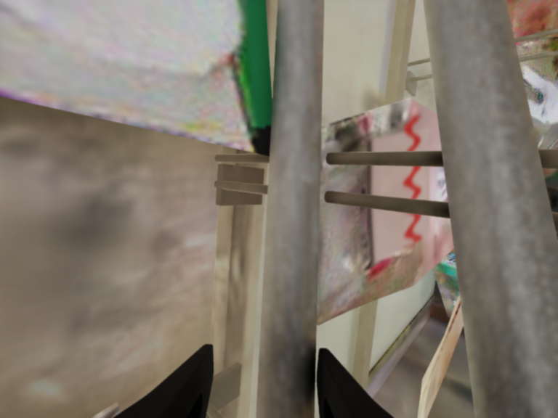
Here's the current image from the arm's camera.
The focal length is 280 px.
Determine whether the tan tag is within 4.6 inches of the end-effector fingertips. Return a boolean.
False
Determine whether the surface at <209, 8> is within 6 inches of the end-effector fingertips. Return a boolean.
True
Determine whether the surface at <442, 362> is within 7 inches of the end-effector fingertips. Return a boolean.
True
Determine whether the surface at <333, 276> is within 3 inches of the end-effector fingertips. Return a boolean.
True
